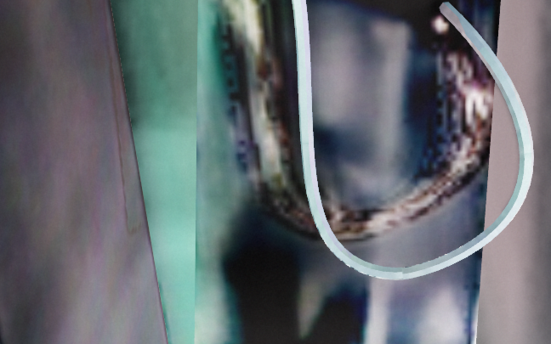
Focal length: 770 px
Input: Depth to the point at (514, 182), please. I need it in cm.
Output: 16.1 centimetres
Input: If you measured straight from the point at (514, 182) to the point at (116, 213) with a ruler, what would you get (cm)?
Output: 10.7 centimetres
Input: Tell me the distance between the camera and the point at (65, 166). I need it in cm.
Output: 17.5 centimetres
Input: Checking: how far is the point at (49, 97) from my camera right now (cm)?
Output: 16.7 centimetres
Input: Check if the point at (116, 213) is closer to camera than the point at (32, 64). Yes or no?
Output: No
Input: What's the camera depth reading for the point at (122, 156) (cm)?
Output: 21.8 centimetres
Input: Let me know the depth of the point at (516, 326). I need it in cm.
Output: 16.8 centimetres
